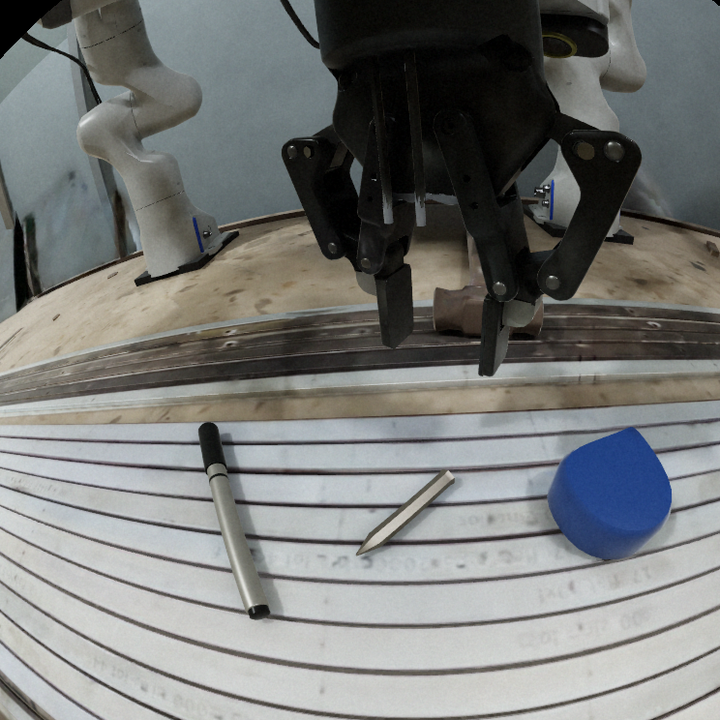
* **closer: the dark bar at (x=212, y=372) or the point at (x=387, y=487):** The point at (x=387, y=487)
* **the blue teardrop-shaped block at (x=602, y=492) camera range:** 12.4 centimeters
* **camera range to the point at (x=486, y=708):** 8.5 centimeters
* **the off-white slat at (x=678, y=641) depth from viewpoint:** 7.6 centimeters
* **viewer distance to the point at (x=190, y=515):** 18.5 centimeters
* **camera range to the point at (x=645, y=397):** 21.2 centimeters
